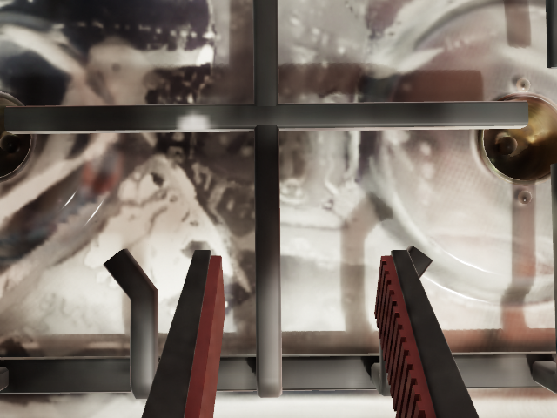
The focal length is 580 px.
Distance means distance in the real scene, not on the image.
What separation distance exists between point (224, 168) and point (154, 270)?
0.197 feet

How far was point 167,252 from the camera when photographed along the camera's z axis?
0.283 m

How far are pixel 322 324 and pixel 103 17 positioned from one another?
0.184m

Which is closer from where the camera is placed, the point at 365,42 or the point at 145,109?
the point at 145,109

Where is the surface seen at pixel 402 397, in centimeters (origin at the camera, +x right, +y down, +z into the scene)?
(2.8, 4.3, 13.3)

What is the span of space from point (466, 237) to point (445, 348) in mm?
151

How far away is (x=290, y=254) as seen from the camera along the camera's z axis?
0.283 meters

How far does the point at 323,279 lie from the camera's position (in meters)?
0.282

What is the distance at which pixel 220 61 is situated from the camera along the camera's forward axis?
0.286 meters

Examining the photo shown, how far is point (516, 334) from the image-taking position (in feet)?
0.924

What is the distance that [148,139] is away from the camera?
285 millimetres

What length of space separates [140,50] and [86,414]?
17.4cm

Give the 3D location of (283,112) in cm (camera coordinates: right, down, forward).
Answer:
(0.2, -3.9, 23.5)

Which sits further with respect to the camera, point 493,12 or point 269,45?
point 493,12

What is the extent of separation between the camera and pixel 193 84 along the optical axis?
0.286 m

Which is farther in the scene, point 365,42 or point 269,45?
point 365,42

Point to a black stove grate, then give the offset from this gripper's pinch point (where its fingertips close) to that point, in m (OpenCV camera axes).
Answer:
(285,370), offset (-0.003, 0.051, 0.095)

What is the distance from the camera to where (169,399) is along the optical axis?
118 millimetres
